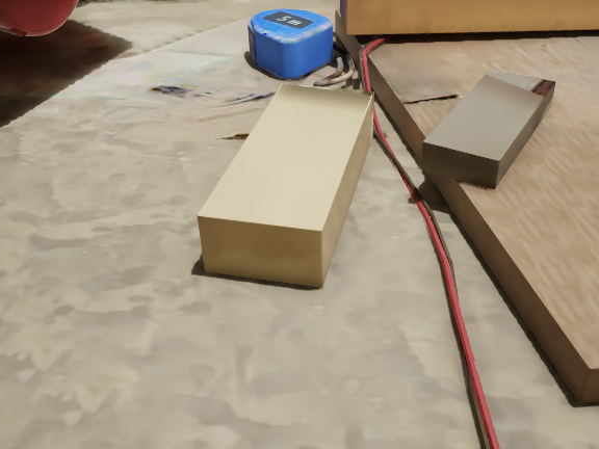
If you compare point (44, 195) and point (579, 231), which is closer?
point (579, 231)

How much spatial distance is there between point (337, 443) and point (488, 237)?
131mm

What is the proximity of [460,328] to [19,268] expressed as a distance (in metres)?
0.216

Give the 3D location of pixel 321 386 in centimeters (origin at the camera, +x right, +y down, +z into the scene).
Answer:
(0.9, 6.5, 27.6)

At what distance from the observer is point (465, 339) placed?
0.286m

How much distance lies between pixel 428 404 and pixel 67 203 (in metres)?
0.236

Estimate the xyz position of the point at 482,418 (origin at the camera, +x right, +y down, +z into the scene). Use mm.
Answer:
(69, 73, 256)

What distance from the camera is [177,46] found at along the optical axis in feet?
1.922

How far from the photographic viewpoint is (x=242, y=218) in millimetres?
314

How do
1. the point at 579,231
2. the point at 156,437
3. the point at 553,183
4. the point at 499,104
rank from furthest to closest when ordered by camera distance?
the point at 499,104 → the point at 553,183 → the point at 579,231 → the point at 156,437

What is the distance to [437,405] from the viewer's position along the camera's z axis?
266 mm

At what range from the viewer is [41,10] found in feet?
1.663

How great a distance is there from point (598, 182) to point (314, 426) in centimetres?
20.4

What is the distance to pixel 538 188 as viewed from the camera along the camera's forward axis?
1.155 feet

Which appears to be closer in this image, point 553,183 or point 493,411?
point 493,411

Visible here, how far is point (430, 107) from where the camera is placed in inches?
17.00

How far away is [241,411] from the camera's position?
26.7 cm
